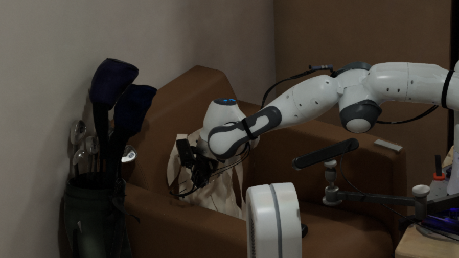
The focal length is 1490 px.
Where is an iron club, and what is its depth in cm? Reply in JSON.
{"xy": [76, 137], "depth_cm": 451.3}
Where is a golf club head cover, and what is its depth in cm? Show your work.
Pixel: (126, 105)
Opposite edges: (104, 173), (141, 84)
Apparent size = sqrt((141 - 104)**2 + (173 - 84)**2) = 96 px
Real size ~ 28.6 cm
Distance = focal length * real size / apparent size = 1490 * 28.6 / 96 = 443.9 cm
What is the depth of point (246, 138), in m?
4.285
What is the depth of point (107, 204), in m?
4.438
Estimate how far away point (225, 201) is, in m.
4.561
